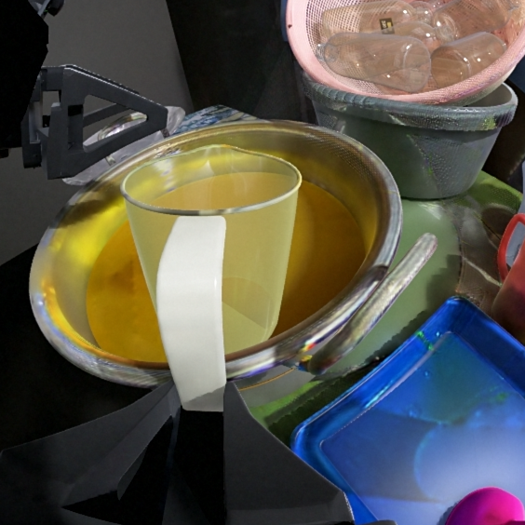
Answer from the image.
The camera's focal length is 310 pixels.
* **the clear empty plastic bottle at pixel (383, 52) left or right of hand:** Right
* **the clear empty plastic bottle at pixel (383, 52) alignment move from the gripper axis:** Right 6.3 in, up 8.5 in
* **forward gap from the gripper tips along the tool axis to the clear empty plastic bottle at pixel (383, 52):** 7.4 in
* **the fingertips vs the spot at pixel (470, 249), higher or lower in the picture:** Lower
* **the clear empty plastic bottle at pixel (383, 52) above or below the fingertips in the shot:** Above
